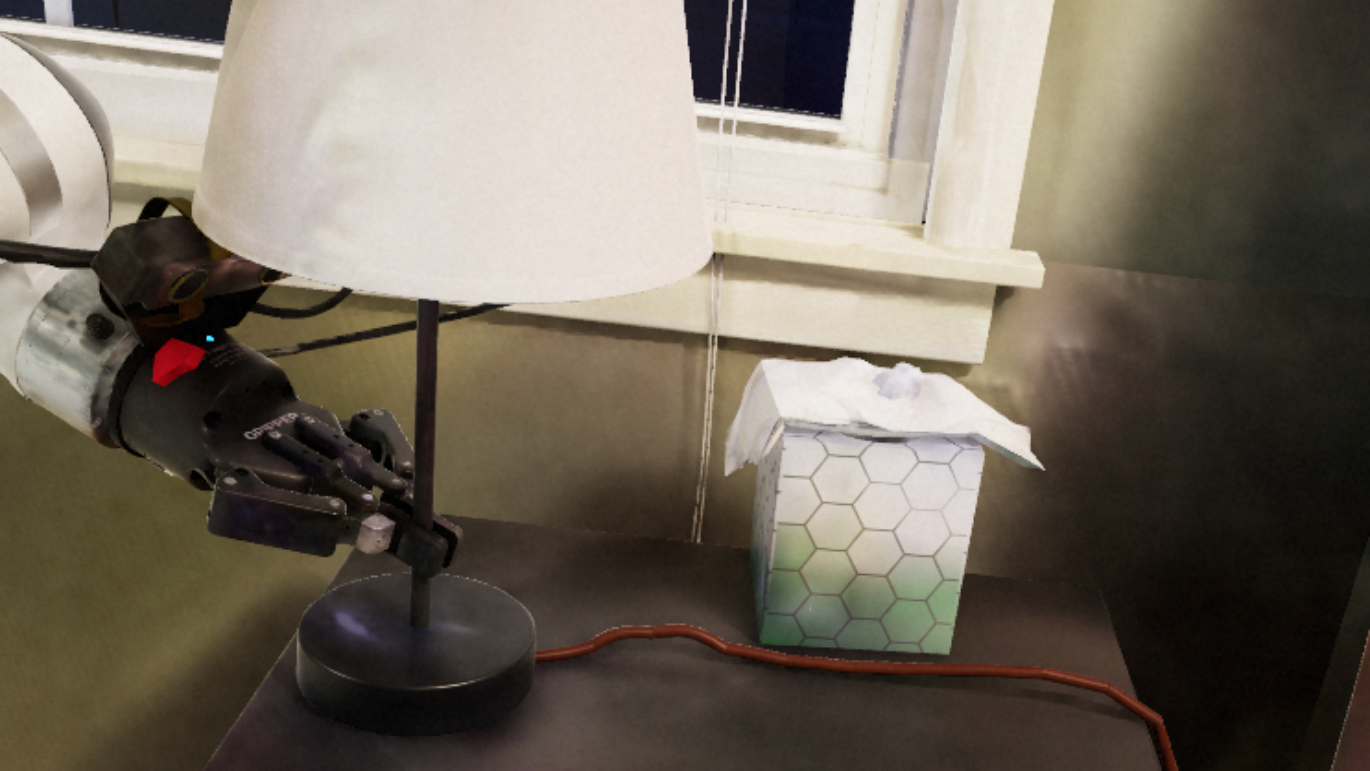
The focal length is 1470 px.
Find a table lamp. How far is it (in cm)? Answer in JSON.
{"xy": [463, 115], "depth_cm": 56.9}
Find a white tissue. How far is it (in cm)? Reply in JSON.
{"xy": [856, 406], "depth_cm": 80.0}
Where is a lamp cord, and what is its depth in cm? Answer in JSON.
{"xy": [808, 663], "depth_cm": 80.6}
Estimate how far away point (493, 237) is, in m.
0.583
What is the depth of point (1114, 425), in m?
1.031
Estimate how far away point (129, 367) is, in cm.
71.3
